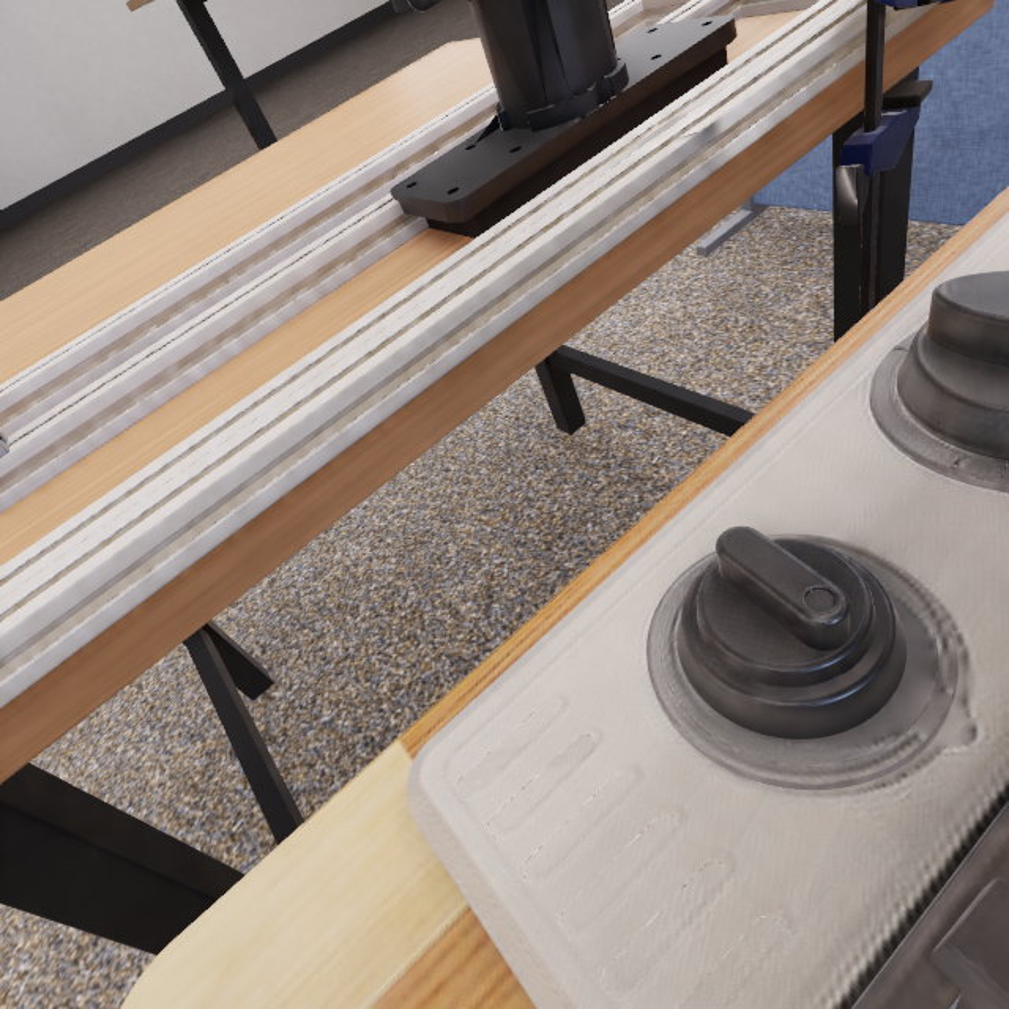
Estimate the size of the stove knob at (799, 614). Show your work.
True size ~ 3.2 cm
Endpoints: (769, 735), (817, 544)
Size in the image = sqrt((817 - 769)**2 + (735 - 544)**2) = 197 px
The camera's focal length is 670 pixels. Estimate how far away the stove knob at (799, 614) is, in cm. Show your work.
Depth = focal length * true size / size in the image = 670 * 3.2 / 197 = 10.9 cm
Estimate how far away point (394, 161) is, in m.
0.415
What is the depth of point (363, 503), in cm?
110.6
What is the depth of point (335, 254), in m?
0.335
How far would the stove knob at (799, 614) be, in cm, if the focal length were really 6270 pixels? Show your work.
Depth = focal length * true size / size in the image = 6270 * 3.2 / 197 = 101.8 cm
